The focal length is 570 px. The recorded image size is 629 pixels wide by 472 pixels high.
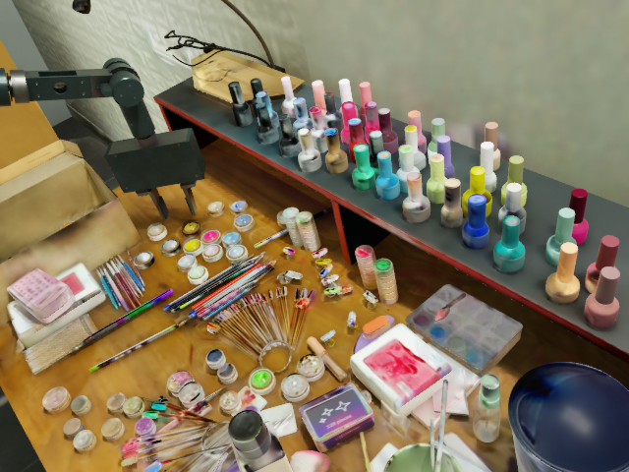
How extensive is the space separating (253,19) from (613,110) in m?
0.804

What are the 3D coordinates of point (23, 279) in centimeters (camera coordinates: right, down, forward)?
(-51.2, 7.7, 99.7)

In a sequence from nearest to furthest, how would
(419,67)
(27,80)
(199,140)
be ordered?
(27,80)
(419,67)
(199,140)

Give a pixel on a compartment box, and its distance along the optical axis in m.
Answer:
[481,326], 0.807 m

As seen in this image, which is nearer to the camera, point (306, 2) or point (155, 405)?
point (155, 405)

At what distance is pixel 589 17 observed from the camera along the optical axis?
67.2cm

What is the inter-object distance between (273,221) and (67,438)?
1.671 feet

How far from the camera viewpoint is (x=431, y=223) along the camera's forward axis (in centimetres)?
78.7

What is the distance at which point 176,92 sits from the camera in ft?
4.025

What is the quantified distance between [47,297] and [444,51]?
759 mm

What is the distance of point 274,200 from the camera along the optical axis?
1.154m

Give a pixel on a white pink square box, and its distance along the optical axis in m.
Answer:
[392, 370], 0.762 m

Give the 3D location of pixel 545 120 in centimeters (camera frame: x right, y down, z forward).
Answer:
(32.7, -16.3, 80.1)

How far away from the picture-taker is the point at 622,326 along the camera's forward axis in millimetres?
615

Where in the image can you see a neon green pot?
(262, 381)

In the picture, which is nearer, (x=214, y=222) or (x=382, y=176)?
(x=382, y=176)

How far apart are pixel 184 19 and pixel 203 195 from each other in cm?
58.4

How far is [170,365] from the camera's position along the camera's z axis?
35.13 inches

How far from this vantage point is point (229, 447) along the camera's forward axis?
746 millimetres

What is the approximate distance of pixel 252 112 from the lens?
1.105 meters

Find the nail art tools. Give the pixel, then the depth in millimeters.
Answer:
(158, 444), 775 millimeters

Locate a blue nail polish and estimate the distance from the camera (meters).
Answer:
(478,202), 0.693 meters
